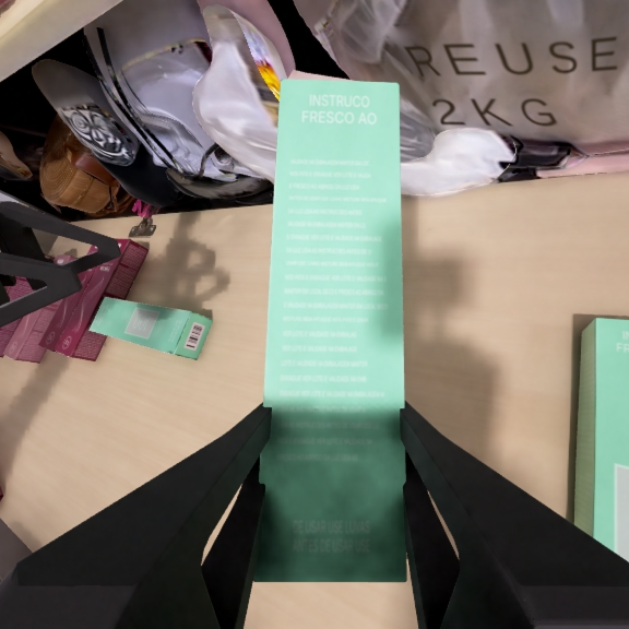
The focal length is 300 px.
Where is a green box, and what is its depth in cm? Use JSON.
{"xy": [165, 331], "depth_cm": 31.7}
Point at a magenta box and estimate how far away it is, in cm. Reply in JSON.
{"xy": [106, 274], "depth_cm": 40.7}
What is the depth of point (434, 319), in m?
0.238
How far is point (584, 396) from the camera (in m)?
0.175
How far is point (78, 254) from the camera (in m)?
0.531
